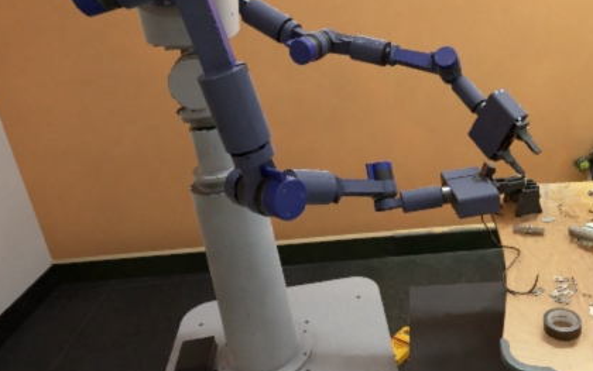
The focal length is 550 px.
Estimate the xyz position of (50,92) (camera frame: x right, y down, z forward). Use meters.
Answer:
(-0.994, -0.387, 2.314)

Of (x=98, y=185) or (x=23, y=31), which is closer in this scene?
(x=23, y=31)

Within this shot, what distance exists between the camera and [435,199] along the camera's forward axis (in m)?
1.11

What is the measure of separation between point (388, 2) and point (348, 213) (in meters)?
0.89

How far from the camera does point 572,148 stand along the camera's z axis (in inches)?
80.63

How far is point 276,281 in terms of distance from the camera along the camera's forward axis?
1.35 metres

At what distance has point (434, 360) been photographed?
1.21 meters

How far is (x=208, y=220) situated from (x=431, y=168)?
3.919 ft

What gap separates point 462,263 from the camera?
222.5 centimetres

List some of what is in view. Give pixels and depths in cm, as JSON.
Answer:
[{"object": "black contactor housing", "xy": [528, 202], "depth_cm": 112.2}]

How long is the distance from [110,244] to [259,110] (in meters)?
1.98

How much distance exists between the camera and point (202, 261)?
253.1 centimetres

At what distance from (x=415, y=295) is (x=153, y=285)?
1456mm

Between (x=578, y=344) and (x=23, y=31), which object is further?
(x=23, y=31)

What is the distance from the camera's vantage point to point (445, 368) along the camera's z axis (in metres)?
1.18

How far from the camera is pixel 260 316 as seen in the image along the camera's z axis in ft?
4.41

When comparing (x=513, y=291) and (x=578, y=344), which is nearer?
(x=578, y=344)

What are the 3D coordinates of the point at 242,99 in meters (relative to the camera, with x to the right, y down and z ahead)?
(-0.075, -0.124, 0.783)
